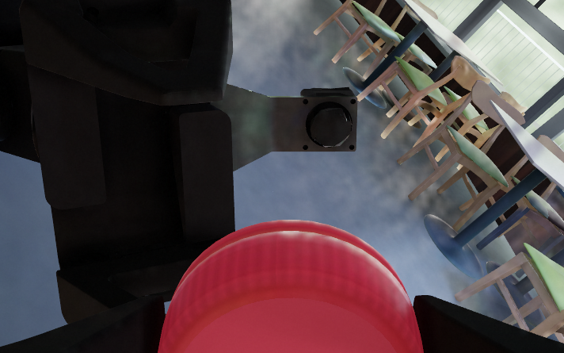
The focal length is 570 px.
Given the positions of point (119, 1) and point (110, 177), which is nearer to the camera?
point (119, 1)

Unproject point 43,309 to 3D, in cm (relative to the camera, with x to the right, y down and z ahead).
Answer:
(-52.6, 29.3, 126.5)

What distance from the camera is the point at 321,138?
0.245 metres

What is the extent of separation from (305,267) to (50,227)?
148.9 centimetres

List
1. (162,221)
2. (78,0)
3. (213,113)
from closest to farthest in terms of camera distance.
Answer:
(78,0), (213,113), (162,221)

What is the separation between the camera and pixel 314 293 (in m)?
0.076

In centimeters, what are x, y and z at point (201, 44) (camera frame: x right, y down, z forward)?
(-2.3, -3.8, 16.2)

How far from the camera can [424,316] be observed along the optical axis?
3.36 inches

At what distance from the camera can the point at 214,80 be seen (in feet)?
0.447

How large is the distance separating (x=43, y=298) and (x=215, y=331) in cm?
134.0

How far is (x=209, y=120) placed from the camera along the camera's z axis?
212mm

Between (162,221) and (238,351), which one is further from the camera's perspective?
(162,221)

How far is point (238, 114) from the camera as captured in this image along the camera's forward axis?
0.246 metres

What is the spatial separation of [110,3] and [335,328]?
144 mm

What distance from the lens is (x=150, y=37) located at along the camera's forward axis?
180 millimetres

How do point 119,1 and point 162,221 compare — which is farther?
point 162,221

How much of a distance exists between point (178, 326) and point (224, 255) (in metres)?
0.012

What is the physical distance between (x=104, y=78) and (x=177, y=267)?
8.6 cm

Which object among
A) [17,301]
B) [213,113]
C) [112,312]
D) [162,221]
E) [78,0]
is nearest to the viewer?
[112,312]

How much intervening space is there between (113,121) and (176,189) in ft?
0.127

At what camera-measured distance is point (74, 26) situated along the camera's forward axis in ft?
0.524

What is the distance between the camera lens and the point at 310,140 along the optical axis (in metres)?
0.256

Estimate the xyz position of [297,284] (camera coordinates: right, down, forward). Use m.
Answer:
(0.002, 0.014, 0.076)
